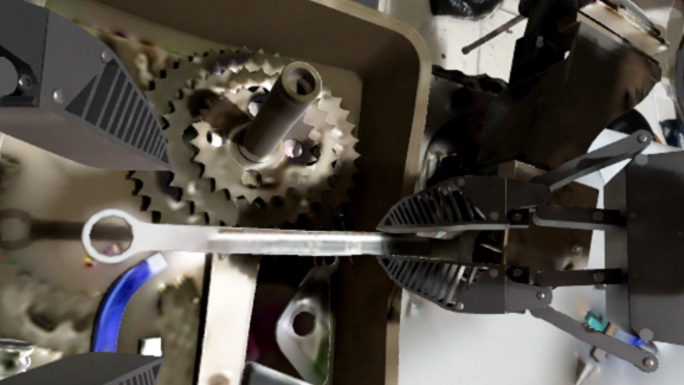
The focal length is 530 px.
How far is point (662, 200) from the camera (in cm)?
21.6
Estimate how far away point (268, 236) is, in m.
0.246
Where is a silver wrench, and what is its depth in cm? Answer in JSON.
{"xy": [178, 235], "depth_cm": 22.9}
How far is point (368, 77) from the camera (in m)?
0.462
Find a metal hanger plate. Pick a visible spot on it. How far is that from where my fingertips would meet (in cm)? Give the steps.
Where the fingertips would meet: at (141, 260), depth ≈ 17.9 cm
Metal hanger plate: at (305, 347), depth ≈ 42.2 cm
Forward = object depth - fingertip depth = 42.2 - 17.9 = 24.3 cm
Right of the fingertips ≈ 3.5 cm
Down from the fingertips ≈ 9.3 cm
Distance = √(forward² + right² + down²) = √(24.3² + 3.5² + 9.3²) = 26.3 cm
